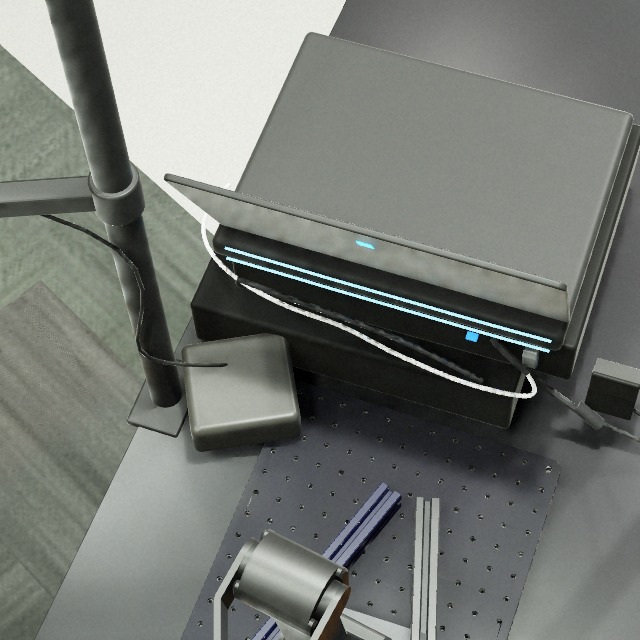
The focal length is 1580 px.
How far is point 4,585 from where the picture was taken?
8.2 ft

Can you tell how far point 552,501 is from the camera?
5.4 ft

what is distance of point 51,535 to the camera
8.3 ft

